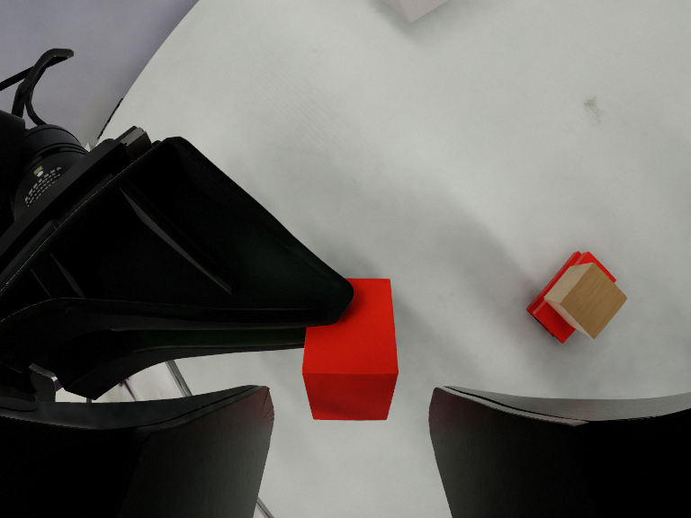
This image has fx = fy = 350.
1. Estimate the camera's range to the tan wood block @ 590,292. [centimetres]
12.7 centimetres
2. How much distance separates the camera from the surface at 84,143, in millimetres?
490 millimetres
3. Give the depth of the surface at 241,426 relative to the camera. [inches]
2.5 inches
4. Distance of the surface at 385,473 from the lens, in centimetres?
23.7 centimetres
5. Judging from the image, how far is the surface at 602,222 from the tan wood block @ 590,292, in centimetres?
9.5 centimetres
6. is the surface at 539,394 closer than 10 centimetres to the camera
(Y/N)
N
